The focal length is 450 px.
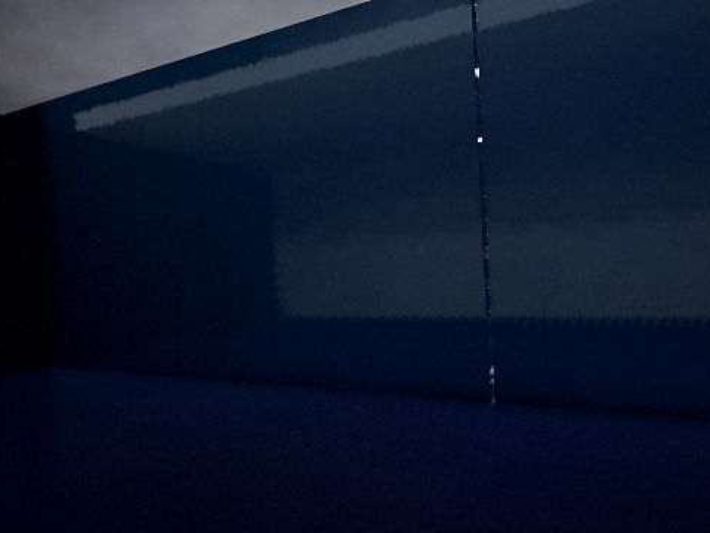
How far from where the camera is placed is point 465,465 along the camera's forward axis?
0.183 m

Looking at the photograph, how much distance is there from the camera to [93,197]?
428 millimetres

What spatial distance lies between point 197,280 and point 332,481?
0.772ft

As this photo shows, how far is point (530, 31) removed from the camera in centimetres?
24.2

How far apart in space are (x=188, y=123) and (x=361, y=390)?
0.249m

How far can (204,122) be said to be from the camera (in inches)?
14.19

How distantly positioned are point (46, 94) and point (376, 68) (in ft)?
0.921

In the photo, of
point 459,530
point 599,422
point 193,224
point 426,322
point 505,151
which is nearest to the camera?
point 459,530

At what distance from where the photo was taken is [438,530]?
0.141 meters

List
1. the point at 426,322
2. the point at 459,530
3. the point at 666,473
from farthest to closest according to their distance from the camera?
the point at 426,322 > the point at 666,473 > the point at 459,530

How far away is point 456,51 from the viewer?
0.860 ft

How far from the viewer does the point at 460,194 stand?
26.4 cm

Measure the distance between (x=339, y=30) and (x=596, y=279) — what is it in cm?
22.7

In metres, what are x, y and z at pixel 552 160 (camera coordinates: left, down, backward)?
(-0.110, -0.059, -0.239)

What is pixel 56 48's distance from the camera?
30.9 cm

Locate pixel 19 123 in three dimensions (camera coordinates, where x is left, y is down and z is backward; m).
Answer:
(0.309, -0.133, -0.446)

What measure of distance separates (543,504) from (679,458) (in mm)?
71

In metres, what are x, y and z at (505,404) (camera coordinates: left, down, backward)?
(-0.087, 0.080, -0.251)

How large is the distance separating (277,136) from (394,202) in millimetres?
105

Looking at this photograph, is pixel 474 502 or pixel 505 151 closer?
pixel 474 502

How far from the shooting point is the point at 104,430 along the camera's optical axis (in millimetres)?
265

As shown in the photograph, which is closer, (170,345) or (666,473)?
(666,473)

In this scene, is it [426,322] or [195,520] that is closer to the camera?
[195,520]
